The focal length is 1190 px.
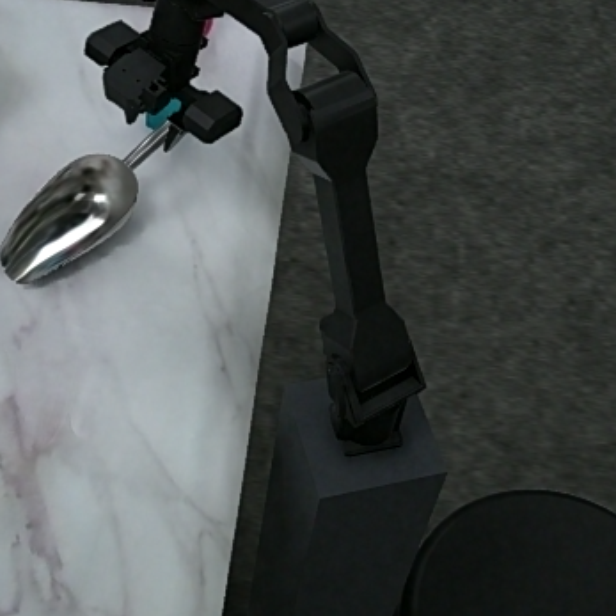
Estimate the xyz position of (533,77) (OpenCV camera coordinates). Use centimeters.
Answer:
(53.3, -54.5, 276.1)

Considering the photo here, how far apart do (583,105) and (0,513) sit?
1933 mm

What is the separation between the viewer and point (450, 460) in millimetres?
2096

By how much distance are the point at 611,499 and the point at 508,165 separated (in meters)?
0.814

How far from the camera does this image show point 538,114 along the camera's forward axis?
268.2cm

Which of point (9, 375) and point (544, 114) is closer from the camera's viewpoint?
point (9, 375)

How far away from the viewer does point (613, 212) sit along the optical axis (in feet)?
8.252

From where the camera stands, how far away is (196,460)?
1.221 metres

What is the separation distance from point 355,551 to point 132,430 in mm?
295

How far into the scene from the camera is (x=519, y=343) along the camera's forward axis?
227.1 centimetres

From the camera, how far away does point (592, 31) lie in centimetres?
289.4

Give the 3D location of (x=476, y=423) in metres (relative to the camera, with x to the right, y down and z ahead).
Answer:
(0.305, 0.208, 2.150)

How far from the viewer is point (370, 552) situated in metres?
1.354

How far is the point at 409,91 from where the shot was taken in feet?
8.798

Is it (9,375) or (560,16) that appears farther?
(560,16)

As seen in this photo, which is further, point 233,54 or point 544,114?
point 544,114

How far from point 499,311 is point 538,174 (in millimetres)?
407
